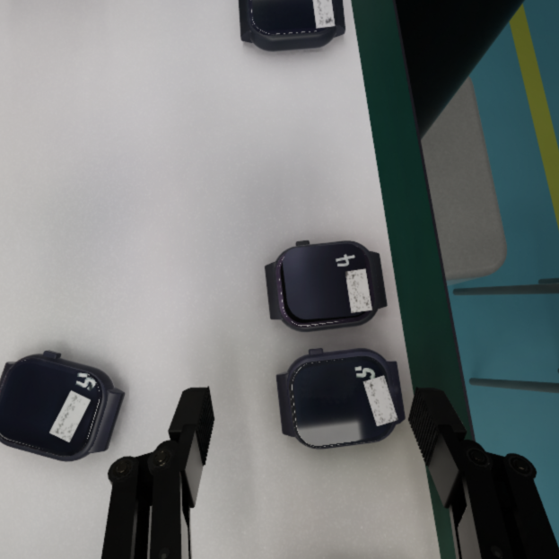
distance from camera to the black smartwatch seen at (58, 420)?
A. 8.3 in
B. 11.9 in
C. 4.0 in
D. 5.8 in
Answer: D
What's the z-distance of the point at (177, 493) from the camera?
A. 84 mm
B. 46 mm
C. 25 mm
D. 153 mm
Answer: A
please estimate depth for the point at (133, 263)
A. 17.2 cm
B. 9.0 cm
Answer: A
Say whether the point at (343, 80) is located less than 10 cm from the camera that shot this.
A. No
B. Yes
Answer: A
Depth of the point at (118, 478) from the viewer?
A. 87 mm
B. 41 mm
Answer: A
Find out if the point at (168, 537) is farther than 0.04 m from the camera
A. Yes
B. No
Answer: A
